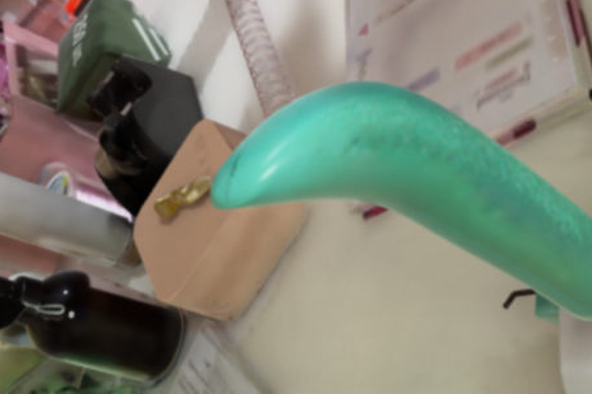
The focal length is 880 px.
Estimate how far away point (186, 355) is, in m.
0.548
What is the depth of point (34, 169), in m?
0.701
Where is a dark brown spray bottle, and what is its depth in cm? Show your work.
Location: (96, 333)
Endpoints: (40, 306), (177, 351)
Size in pixels = sqrt((177 - 40)**2 + (351 - 306)**2) = 144 px
True size ~ 8.9 cm
Distance from the camera = focal length * true size / size in pixels = 880 * 8.9 / 144 = 54.4 cm
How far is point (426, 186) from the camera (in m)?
0.173
